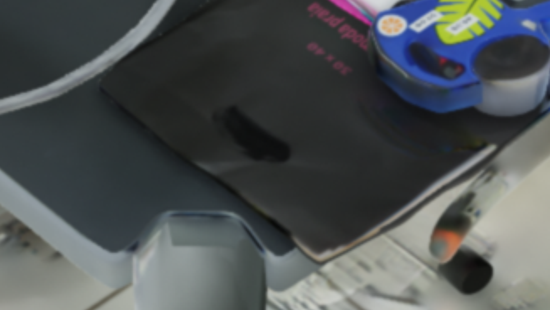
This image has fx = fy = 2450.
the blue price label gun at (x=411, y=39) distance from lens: 7.2 feet
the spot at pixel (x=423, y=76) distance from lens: 7.1 feet
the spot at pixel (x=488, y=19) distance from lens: 7.2 feet
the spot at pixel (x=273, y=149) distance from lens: 7.0 feet
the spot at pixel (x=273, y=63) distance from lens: 7.3 feet
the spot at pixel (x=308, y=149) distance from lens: 7.0 feet
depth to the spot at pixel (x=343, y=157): 7.0 feet
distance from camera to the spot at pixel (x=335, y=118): 7.1 feet
